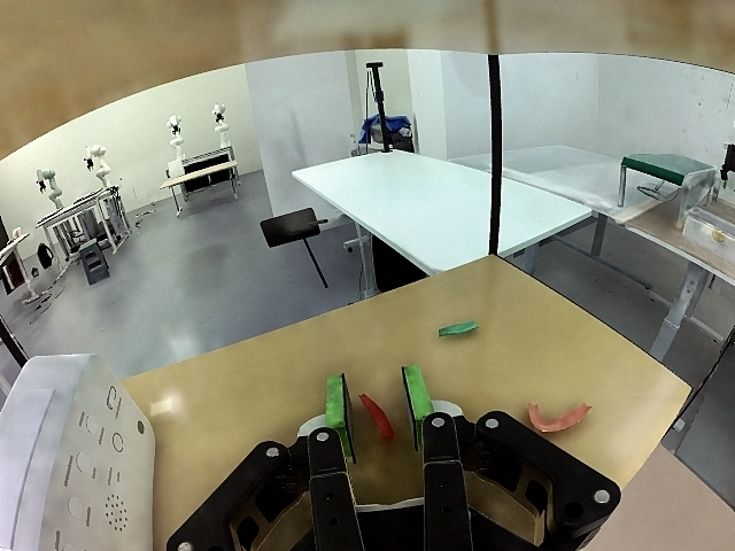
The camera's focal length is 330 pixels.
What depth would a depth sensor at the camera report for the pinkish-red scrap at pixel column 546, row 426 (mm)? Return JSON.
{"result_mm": 125}
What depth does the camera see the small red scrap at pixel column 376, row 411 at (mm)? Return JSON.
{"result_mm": 149}
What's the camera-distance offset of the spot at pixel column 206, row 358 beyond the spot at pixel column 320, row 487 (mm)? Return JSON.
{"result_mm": 114}
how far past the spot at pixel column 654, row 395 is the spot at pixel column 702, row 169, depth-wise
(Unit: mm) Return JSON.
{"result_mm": 532}
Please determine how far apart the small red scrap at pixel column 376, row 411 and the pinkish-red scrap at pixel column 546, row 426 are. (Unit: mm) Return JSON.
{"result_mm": 82}
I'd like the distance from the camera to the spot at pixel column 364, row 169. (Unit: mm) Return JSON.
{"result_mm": 1401}
